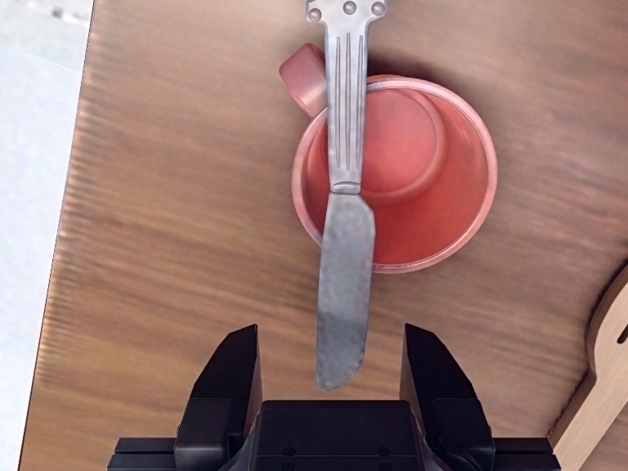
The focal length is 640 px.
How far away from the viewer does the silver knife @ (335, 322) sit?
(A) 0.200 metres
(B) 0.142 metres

(A)

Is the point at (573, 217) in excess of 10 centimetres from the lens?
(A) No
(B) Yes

(B)

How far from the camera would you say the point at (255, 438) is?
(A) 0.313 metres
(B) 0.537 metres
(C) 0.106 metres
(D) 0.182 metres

(C)

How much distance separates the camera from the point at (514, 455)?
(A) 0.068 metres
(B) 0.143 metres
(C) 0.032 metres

(B)

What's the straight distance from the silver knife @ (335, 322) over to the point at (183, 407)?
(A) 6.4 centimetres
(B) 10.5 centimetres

(B)

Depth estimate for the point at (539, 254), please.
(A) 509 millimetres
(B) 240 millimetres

(B)

